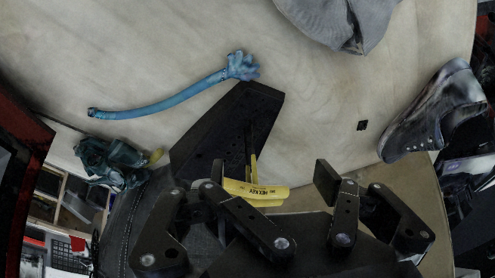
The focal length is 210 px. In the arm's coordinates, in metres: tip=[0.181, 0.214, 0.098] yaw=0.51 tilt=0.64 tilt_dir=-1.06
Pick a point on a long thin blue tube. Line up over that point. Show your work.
Long thin blue tube: at (242, 68)
Going straight down, the gripper lands at: (258, 76)
Error right in the image ~ -0.020 m
Error up in the image ~ 0.022 m
Image right, in the arm's axes = (cos(yaw), sin(yaw)) = (cos(0.51), sin(0.51)) = (0.873, 0.488)
Image up, in the arm's axes = (-sin(yaw), cos(yaw)) = (-0.488, 0.873)
Move = error right * image right + error up * image up = -0.020 * (0.873, 0.488) + 0.022 * (-0.488, 0.873) = (-0.028, 0.009) m
New position = tip + move = (0.181, 0.214) + (-0.028, 0.009) = (0.153, 0.223) m
Length of the move = sqrt((-0.028)**2 + 0.009**2) = 0.029 m
Lined up already (within 0.02 m)? 0.029 >= 0.02, so no
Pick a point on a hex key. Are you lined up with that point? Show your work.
Hex key: at (255, 188)
Going straight down, the gripper lands at: (258, 76)
Error right in the image ~ -0.006 m
Error up in the image ~ -0.044 m
Image right, in the arm's axes = (cos(yaw), sin(yaw)) = (cos(0.51), sin(0.51)) = (0.873, 0.488)
Image up, in the arm's axes = (-sin(yaw), cos(yaw)) = (-0.488, 0.873)
Move = error right * image right + error up * image up = -0.006 * (0.873, 0.488) + (-0.044) * (-0.488, 0.873) = (0.016, -0.041) m
New position = tip + move = (0.181, 0.214) + (0.016, -0.041) = (0.197, 0.173) m
Length of the move = sqrt(0.016**2 + (-0.041)**2) = 0.044 m
Lined up (within 0.02 m)? 0.044 >= 0.02, so no
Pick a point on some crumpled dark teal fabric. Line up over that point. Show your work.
Crumpled dark teal fabric: at (102, 158)
Going straight down, the gripper lands at: (258, 76)
Error right in the image ~ -0.237 m
Error up in the image ~ -0.112 m
Image right, in the arm's axes = (cos(yaw), sin(yaw)) = (cos(0.51), sin(0.51)) = (0.873, 0.488)
Image up, in the arm's axes = (-sin(yaw), cos(yaw)) = (-0.488, 0.873)
Move = error right * image right + error up * image up = -0.237 * (0.873, 0.488) + (-0.112) * (-0.488, 0.873) = (-0.152, -0.213) m
New position = tip + move = (0.181, 0.214) + (-0.152, -0.213) = (0.029, 0.001) m
Length of the move = sqrt((-0.152)**2 + (-0.213)**2) = 0.262 m
Lined up already (within 0.02 m)? 0.262 >= 0.02, so no
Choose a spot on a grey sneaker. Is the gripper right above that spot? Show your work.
Grey sneaker: at (448, 100)
Going straight down, the gripper lands at: (258, 76)
Error right in the image ~ 0.244 m
Error up in the image ~ 0.048 m (as if seen from straight overhead; perspective puts the point's pixel below the landing spot)
Image right, in the arm's axes = (cos(yaw), sin(yaw)) = (cos(0.51), sin(0.51)) = (0.873, 0.488)
Image up, in the arm's axes = (-sin(yaw), cos(yaw)) = (-0.488, 0.873)
Move = error right * image right + error up * image up = 0.244 * (0.873, 0.488) + 0.048 * (-0.488, 0.873) = (0.190, 0.161) m
New position = tip + move = (0.181, 0.214) + (0.190, 0.161) = (0.371, 0.375) m
Length of the move = sqrt(0.190**2 + 0.161**2) = 0.249 m
Lined up (within 0.02 m)? 0.249 >= 0.02, so no
